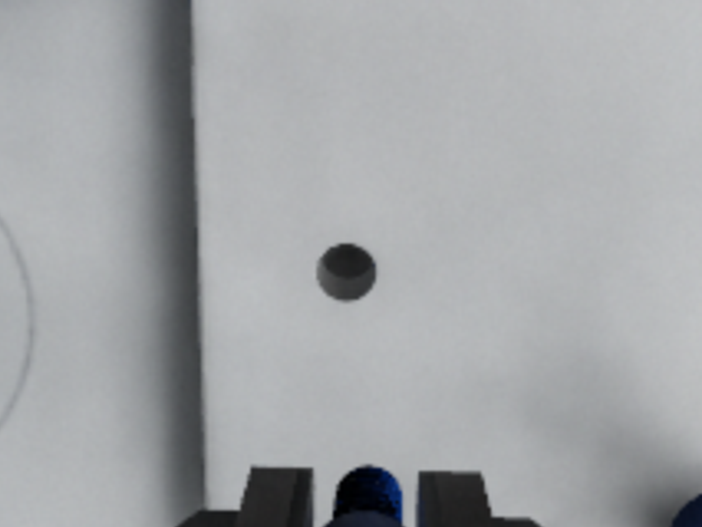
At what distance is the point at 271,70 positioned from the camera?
213mm

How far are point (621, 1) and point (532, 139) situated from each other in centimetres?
2.4

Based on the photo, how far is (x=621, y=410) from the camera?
0.23 metres

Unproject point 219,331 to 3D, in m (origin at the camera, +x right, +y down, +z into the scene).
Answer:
(-0.020, 0.010, 0.223)

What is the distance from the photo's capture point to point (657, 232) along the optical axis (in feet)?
0.72

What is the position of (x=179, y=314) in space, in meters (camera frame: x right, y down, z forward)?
(-0.028, 0.008, 0.237)

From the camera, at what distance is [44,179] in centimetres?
23.2

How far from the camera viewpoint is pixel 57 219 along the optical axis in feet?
0.77

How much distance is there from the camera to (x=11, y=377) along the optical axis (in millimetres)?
240

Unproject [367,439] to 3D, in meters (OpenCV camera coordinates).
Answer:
(0.003, 0.027, 0.227)

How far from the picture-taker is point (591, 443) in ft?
0.74

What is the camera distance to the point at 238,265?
221 mm

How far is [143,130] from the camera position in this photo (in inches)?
9.04
